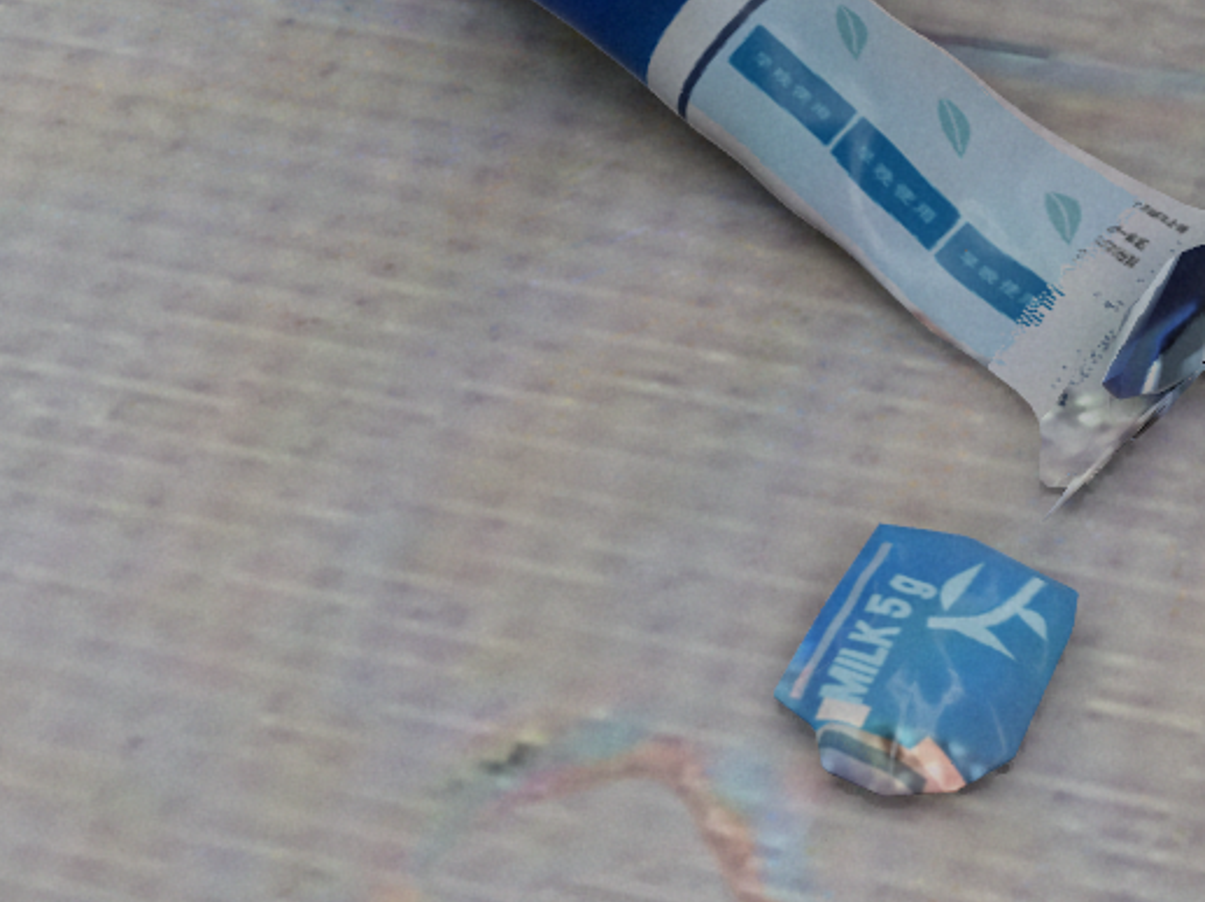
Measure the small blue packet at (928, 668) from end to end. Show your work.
Real size ≈ 4.0 cm
Edge pixels: (818, 614), (1029, 719)
Size in pixels = √((1029 − 818)² + (719 − 614)²) = 236 px
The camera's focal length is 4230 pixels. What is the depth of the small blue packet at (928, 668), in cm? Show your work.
Distance = focal length × real size ÷ size in pixels = 4230 × 4.0 ÷ 236 = 71.7 cm
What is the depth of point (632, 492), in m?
0.727
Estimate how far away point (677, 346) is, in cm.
74.3
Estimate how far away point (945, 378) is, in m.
0.733
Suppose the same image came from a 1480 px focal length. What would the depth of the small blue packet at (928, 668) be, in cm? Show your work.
Distance = focal length × real size ÷ size in pixels = 1480 × 4.0 ÷ 236 = 25.1 cm
